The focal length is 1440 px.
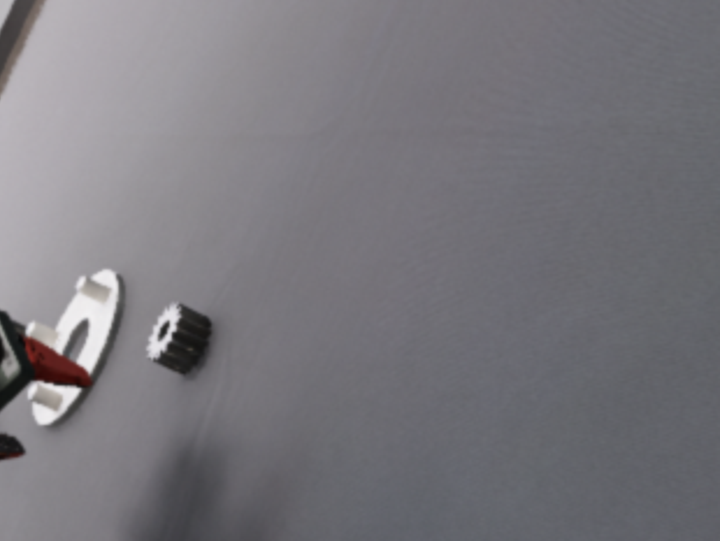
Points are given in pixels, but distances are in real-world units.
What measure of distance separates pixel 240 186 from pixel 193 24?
0.317 m

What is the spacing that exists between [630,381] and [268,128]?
1.641 feet

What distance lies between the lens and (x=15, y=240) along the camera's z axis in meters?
1.499

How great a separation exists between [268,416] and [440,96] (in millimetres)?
205

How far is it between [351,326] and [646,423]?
260mm

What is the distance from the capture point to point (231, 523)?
80.3 centimetres

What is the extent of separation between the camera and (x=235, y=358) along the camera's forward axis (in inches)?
35.27

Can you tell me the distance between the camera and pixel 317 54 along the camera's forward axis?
1.005 meters

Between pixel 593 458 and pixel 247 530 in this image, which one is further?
pixel 247 530

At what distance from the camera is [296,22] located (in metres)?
1.068

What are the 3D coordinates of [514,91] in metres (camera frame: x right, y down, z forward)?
(0.078, -0.091, 0.753)

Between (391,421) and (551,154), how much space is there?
0.149m

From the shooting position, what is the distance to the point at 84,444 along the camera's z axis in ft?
3.465

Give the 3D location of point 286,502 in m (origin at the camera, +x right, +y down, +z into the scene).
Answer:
(-0.039, 0.123, 0.760)

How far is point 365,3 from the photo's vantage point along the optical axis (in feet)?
3.186

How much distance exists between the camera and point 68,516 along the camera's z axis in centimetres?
102.0

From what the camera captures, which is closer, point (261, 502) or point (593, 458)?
point (593, 458)

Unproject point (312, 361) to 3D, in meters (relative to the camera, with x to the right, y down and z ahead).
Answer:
(-0.027, 0.051, 0.808)

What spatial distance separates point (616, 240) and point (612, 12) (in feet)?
0.457

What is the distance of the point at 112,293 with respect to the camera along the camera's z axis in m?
1.127
